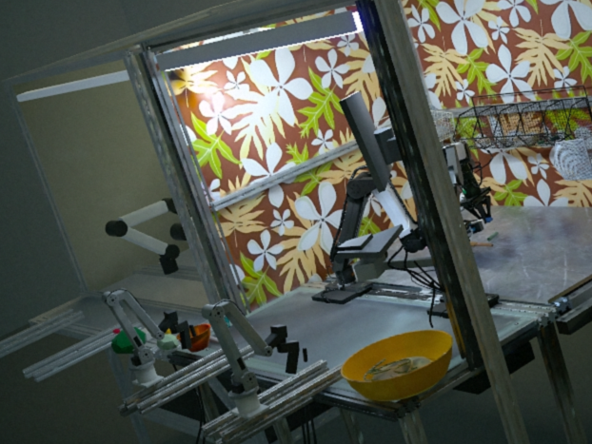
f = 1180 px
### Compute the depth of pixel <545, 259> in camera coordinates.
3.65m

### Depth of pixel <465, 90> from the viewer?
4.32m

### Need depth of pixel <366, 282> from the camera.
3.91m

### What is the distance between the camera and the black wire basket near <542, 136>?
3.85m

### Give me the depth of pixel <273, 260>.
4.15m

